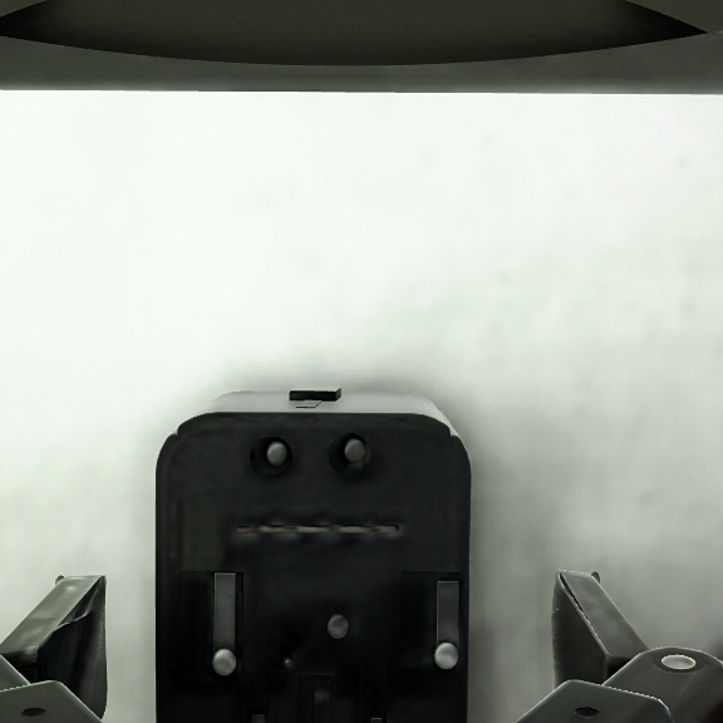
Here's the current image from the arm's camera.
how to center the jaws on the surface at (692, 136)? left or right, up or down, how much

Right by 0.067 m and up by 0.085 m

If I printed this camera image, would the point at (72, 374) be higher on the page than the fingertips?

Yes

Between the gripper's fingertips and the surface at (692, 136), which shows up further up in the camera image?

The surface at (692, 136)

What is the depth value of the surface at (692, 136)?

0.207 m

